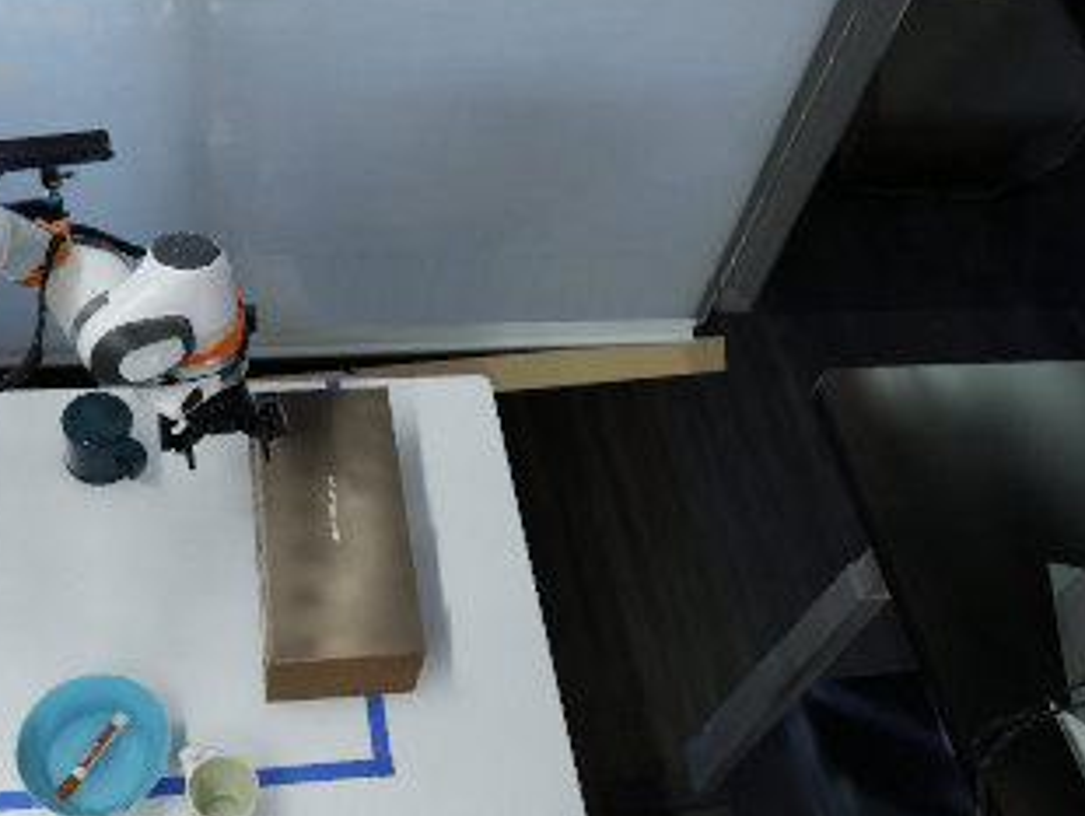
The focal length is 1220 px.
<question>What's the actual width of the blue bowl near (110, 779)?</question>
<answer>Edge to edge, the blue bowl near (110, 779) spans 0.6 ft.</answer>
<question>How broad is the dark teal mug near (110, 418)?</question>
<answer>The true width of the dark teal mug near (110, 418) is 0.3 ft.</answer>
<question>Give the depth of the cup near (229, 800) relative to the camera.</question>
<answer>The cup near (229, 800) sits 4.9 ft from the camera.</answer>
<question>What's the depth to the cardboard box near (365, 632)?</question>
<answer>Looking through the camera, the cardboard box near (365, 632) is about 4.9 ft away.</answer>
